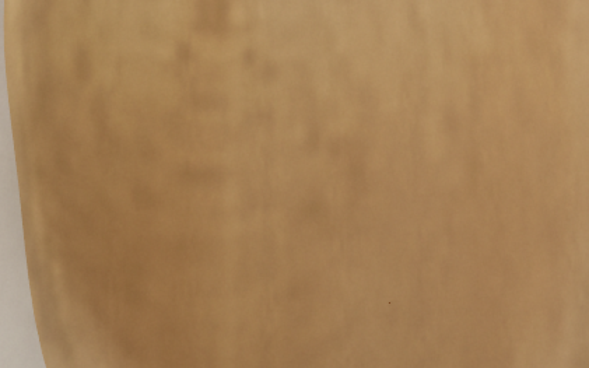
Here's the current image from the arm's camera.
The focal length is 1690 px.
[INFO] estimated depth of the spot at (136, 94): 17.6 cm
[INFO] estimated depth of the spot at (568, 343): 16.1 cm
[INFO] the spot at (354, 4) z-depth: 18.0 cm
[INFO] closer: the spot at (20, 302) or the spot at (41, 339): the spot at (41, 339)
[INFO] the spot at (465, 263) depth: 16.7 cm
[INFO] the spot at (585, 195) depth from viewpoint: 16.7 cm
